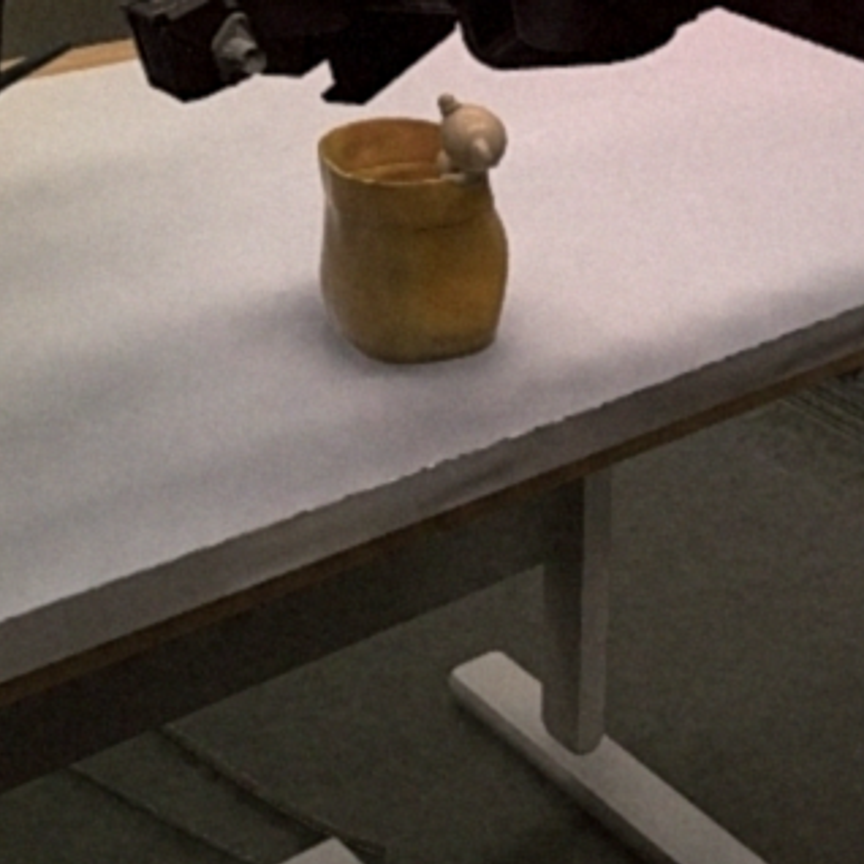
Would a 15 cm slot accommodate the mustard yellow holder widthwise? yes
